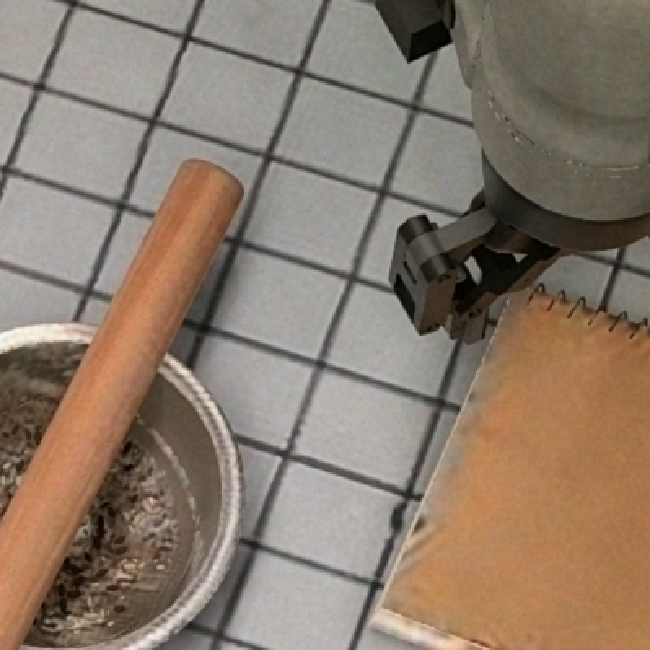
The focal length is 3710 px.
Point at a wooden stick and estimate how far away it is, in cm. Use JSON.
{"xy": [153, 269], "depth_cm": 140.3}
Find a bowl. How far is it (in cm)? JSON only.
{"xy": [149, 621], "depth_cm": 142.1}
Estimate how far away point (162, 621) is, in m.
1.387
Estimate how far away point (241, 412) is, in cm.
146.2
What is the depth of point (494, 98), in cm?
122.6
